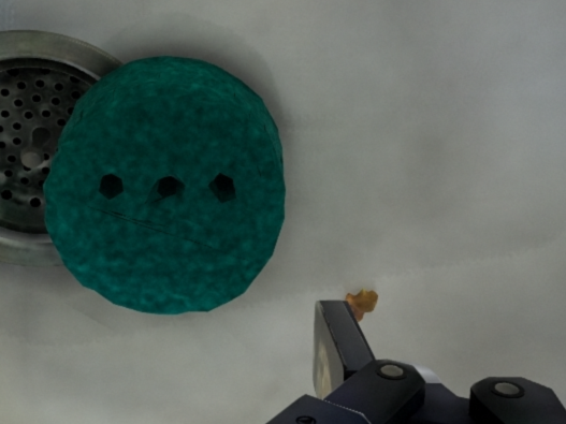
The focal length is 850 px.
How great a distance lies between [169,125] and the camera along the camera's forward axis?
29.8 cm

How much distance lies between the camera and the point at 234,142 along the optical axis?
30.4 cm

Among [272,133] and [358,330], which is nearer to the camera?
[358,330]

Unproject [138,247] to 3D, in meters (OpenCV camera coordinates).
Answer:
(-0.055, 0.013, 0.319)

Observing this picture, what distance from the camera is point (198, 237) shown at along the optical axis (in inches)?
12.67

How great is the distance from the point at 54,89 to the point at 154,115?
79 mm

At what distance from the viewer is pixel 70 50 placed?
0.321 m

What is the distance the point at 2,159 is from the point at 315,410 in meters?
0.274

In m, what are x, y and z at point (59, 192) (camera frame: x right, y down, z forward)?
(-0.081, -0.007, 0.305)

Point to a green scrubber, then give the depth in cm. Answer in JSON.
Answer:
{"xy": [124, 173], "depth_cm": 30.5}

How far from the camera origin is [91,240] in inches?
12.37

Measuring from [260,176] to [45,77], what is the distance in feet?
0.352

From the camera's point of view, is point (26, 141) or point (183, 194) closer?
point (183, 194)

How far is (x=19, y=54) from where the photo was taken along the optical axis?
0.322m

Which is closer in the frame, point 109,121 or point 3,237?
point 109,121

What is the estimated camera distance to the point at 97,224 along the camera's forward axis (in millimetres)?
312

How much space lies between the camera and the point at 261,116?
0.320 m

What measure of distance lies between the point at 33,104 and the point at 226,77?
92 millimetres
